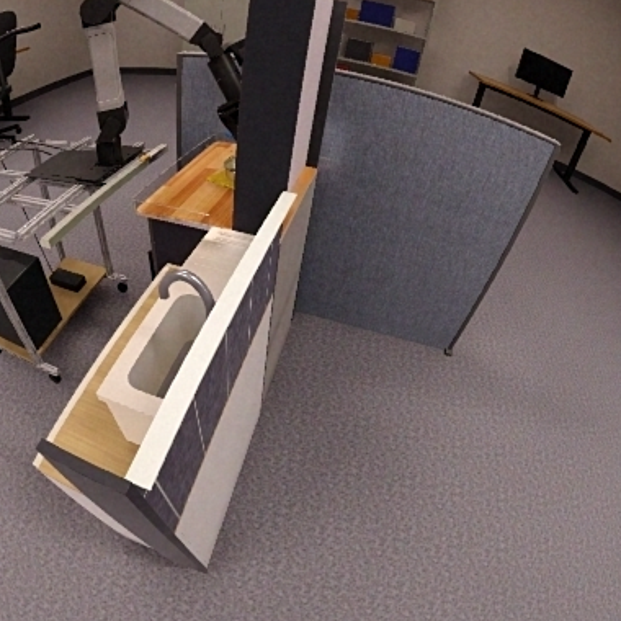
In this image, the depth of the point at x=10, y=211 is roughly 157.1 cm.
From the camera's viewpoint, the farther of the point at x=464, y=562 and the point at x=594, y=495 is the point at x=594, y=495.
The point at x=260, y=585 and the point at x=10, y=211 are 210.5 cm apart.
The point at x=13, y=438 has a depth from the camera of 83.0 cm.
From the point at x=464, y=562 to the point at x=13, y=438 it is 132.1 cm.
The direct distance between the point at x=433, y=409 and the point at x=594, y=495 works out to 71.4 cm.
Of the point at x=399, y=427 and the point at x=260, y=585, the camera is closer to the point at x=260, y=585.
